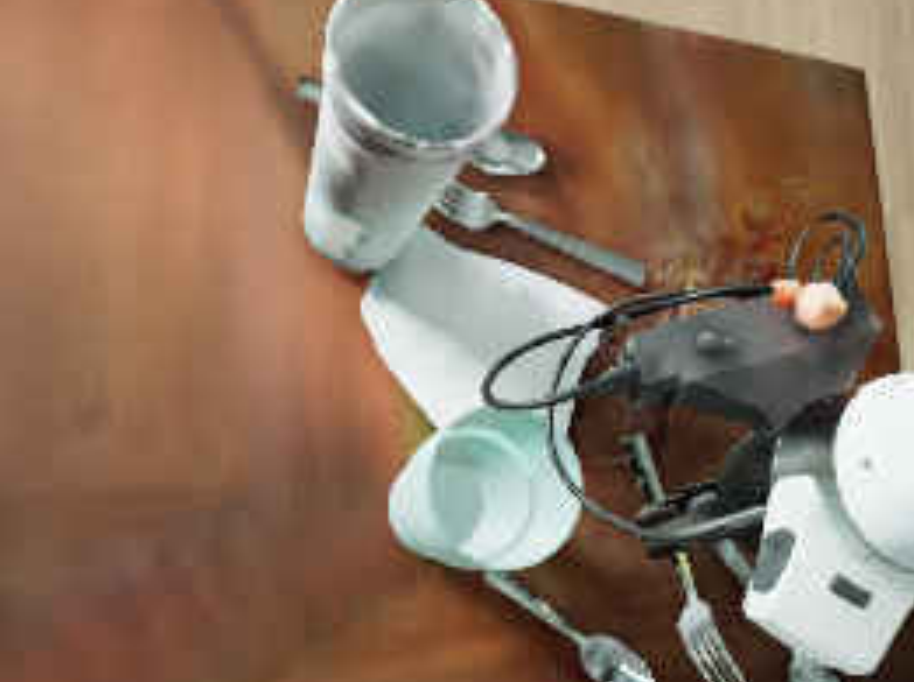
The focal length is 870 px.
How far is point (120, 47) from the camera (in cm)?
55.6
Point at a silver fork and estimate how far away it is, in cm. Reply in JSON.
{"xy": [698, 617], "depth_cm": 59.5}
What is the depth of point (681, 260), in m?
0.679
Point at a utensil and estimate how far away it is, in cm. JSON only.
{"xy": [481, 211], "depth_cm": 62.1}
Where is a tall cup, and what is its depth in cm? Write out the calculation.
Pixel: (407, 36)
Edges: (322, 111), (496, 132)
Span in pixels = √((496 - 322)² + (132 - 111)²) = 175 px
True span ≈ 8.7 cm
Distance = focal length · true span / span in pixels = 870 · 8.7 / 175 = 43.3 cm
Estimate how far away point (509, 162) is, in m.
0.634
